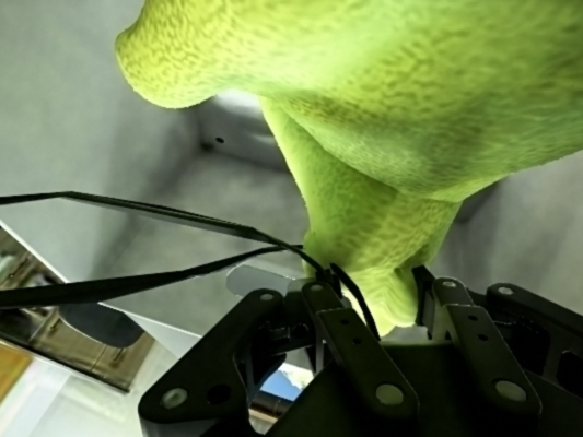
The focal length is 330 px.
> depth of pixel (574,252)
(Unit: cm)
Estimated at 15.8 cm.
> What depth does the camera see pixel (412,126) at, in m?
Close to 0.076 m.
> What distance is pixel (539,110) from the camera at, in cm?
Roughly 6.5 cm from the viewpoint.
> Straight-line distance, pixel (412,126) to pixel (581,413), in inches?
I'd say 2.9 in.
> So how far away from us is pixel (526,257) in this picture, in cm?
That's 19.4 cm.
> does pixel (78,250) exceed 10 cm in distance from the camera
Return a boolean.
true
